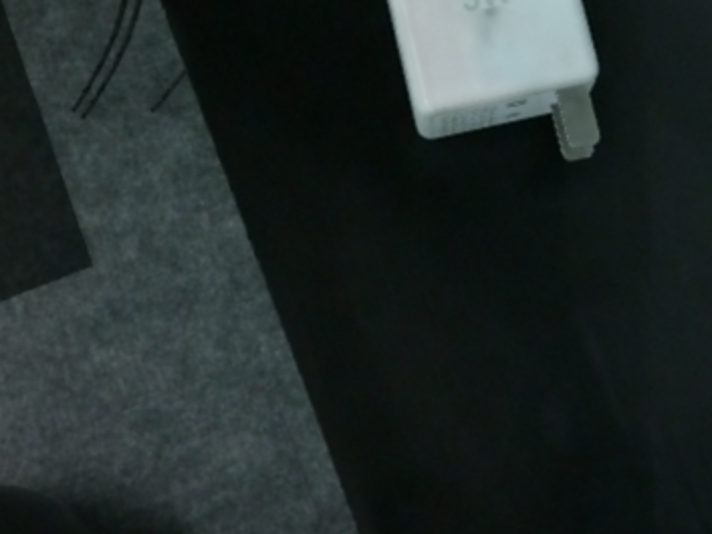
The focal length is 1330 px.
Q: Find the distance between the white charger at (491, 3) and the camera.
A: Depth: 30.3 centimeters.
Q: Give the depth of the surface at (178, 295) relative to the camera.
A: It's roughly 100.6 centimeters from the lens.
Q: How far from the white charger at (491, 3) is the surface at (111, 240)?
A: My estimate is 74.5 centimeters.
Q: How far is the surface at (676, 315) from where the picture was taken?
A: The camera is 31.9 centimeters from the surface at (676, 315).
